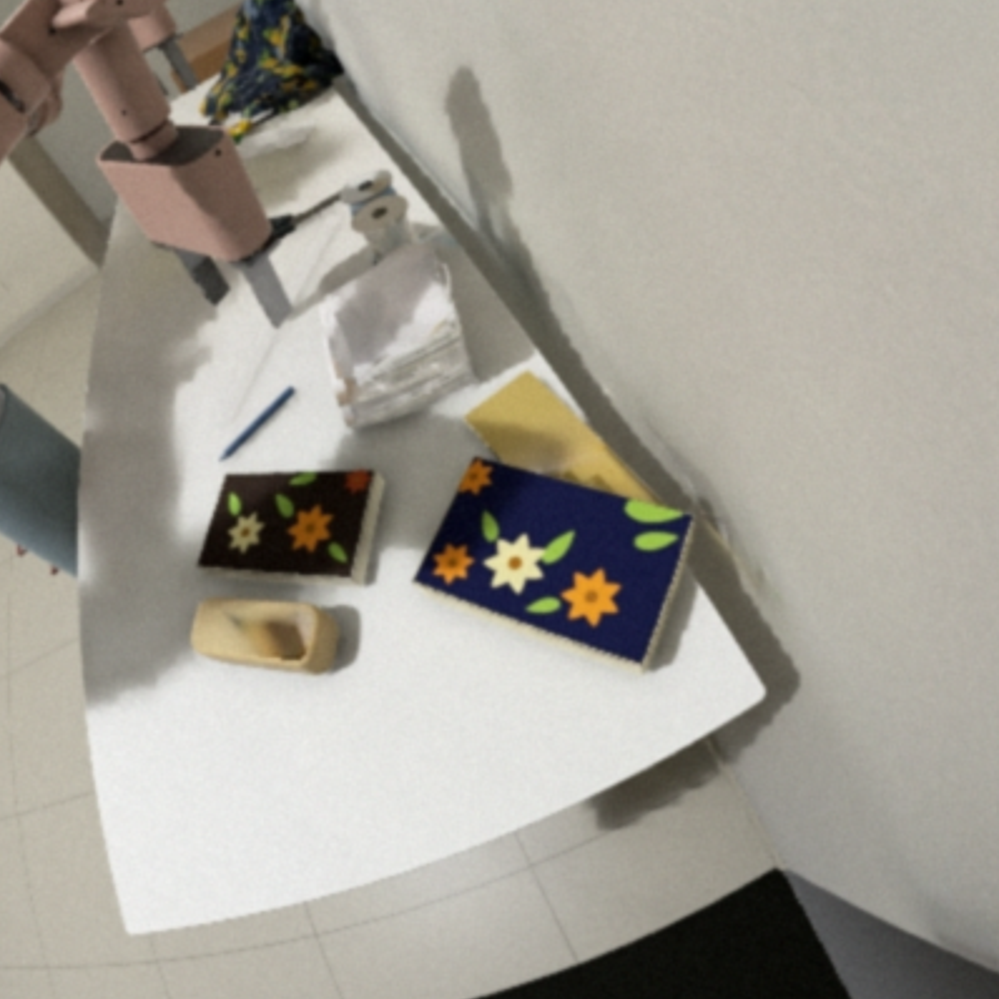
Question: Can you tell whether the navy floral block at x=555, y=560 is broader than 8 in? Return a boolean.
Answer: False

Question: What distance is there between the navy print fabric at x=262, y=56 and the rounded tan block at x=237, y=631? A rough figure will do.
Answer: 51 in

